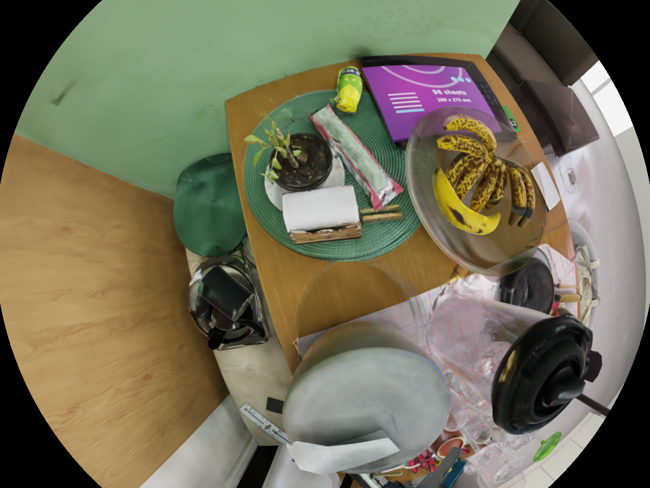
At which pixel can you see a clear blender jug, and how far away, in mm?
(469,341), 230 mm

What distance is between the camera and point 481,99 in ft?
1.237

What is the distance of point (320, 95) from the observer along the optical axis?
1.417ft

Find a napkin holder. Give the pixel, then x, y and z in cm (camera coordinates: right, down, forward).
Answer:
(301,217), at (-3.5, -4.0, 33.7)

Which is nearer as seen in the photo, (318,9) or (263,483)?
(318,9)

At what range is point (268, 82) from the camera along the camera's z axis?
1.473 ft

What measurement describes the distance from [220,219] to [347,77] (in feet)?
1.902

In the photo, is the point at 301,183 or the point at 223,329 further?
the point at 223,329

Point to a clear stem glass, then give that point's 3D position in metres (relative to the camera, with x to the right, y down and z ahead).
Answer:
(452, 423), at (0.211, 0.296, 0.251)

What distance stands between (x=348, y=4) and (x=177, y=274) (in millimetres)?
975

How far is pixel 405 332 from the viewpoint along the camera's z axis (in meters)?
0.377

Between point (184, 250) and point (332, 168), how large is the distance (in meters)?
0.760

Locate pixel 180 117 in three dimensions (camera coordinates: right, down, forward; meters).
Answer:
(-0.370, -0.324, 0.437)

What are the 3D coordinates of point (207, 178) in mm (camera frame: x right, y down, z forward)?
(-411, -231, 704)

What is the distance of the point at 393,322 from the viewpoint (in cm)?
38.1

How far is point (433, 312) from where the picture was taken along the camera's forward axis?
37.6cm

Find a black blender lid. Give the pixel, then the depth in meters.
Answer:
(538, 388), 0.111 meters

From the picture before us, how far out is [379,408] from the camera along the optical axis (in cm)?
21.2

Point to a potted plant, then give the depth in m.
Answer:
[312, 166], 0.341 m

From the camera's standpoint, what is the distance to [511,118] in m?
0.394

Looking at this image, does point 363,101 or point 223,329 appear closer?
point 363,101

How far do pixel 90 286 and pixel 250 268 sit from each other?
0.500 metres
